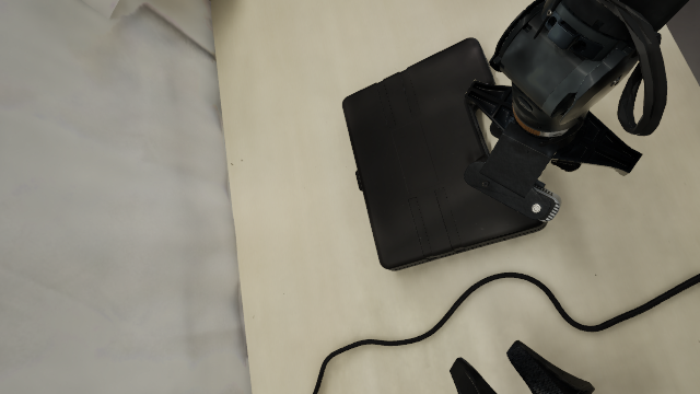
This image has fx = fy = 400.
Q1. How far does the camera sit from the spot at pixel (638, 102) in cm? Return JSON.
A1. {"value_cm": 47.7}

Q2. From this vantage point, how far off is the black cord at (636, 312) in cm? Return JSON.
A2. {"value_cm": 43.5}

Q3. What's the range from the camera to the spot at pixel (573, 215) in cm? Return JSON.
A3. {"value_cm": 48.6}

Q4. Please compare the spot at pixel (351, 368) and the spot at pixel (221, 96) and say which is nearer to the camera. Return JSON.
A4. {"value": "spot at pixel (351, 368)"}

Q5. Camera-to-spot at pixel (139, 137) range in cm? Return JSON.
A5. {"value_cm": 62.0}

Q6. Okay, the spot at pixel (549, 372) versus the spot at pixel (119, 375): which one's closer to the camera? Return JSON.
A6. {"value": "spot at pixel (549, 372)"}

